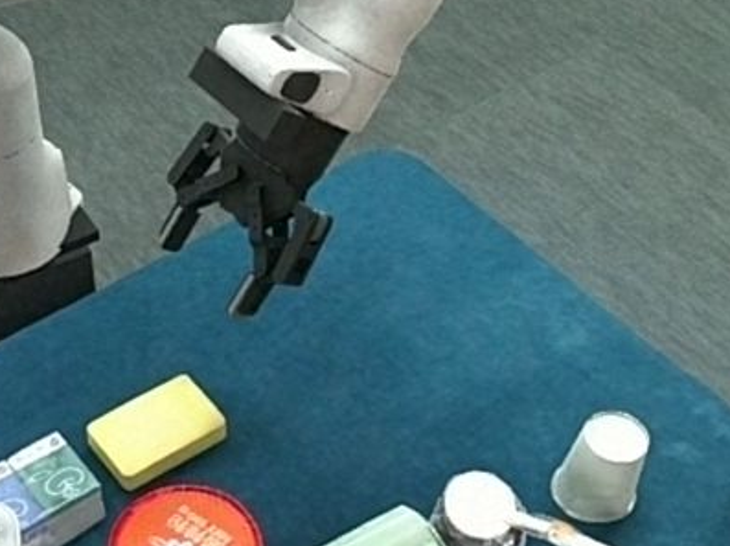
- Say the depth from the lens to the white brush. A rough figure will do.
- 43 inches
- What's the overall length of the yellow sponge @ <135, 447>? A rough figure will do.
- 5 inches
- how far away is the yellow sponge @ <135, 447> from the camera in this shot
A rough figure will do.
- 45 inches
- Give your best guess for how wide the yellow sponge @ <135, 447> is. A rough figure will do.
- 3 inches
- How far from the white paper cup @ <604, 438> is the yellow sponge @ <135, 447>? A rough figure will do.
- 16 inches
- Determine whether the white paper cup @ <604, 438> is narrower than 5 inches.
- Yes
